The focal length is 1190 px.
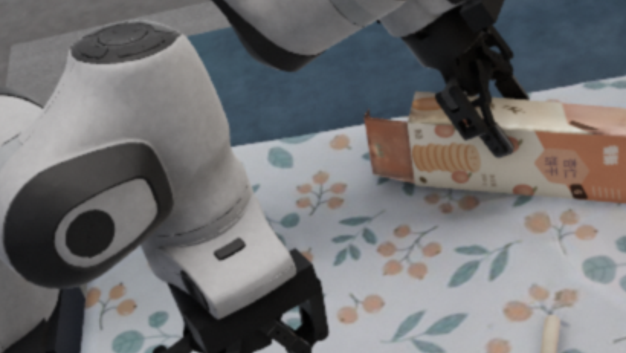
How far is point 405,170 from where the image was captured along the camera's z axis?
1.321m

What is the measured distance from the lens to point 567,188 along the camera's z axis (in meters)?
1.261

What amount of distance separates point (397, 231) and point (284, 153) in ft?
0.657

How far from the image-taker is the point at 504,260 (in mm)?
1221

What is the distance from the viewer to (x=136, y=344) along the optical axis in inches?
48.16

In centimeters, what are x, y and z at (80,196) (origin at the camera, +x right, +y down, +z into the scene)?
(-14.0, 1.2, 71.4)

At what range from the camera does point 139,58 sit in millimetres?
734

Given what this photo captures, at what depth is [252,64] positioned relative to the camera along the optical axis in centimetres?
156.1

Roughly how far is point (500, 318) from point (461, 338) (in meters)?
0.044

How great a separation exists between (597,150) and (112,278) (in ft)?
1.751

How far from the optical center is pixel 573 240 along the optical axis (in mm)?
1224

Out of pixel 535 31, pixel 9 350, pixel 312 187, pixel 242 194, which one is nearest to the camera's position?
pixel 242 194

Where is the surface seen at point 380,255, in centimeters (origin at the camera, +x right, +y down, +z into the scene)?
(7.2, 8.4, 125.8)

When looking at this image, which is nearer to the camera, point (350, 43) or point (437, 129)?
point (437, 129)

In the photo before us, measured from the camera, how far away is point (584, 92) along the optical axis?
1397mm

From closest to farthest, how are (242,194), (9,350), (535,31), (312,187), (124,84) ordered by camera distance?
(124,84) < (242,194) < (9,350) < (312,187) < (535,31)

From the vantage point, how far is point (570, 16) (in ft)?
4.967

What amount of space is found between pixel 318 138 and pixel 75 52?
2.270 ft

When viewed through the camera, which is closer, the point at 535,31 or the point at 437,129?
the point at 437,129

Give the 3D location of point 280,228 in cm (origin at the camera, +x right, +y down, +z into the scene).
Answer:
(-3.6, 5.7, 131.6)

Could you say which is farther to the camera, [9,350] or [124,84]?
[9,350]

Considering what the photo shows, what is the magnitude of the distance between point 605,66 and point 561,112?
220 mm

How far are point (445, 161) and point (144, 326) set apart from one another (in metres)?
0.365
